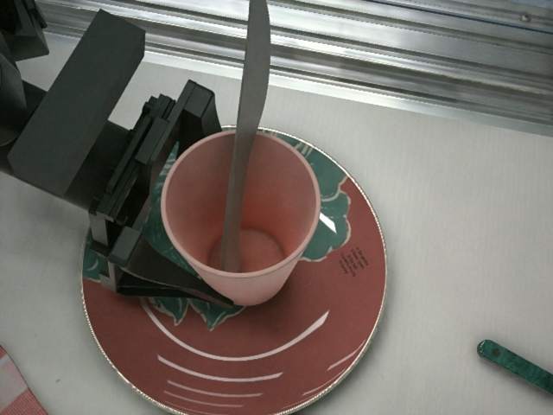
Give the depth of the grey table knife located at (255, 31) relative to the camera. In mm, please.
about 300 mm
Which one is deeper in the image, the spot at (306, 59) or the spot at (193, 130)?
the spot at (306, 59)
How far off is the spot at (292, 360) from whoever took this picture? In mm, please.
about 438 mm
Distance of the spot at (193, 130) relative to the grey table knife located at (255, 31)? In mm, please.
about 101 mm
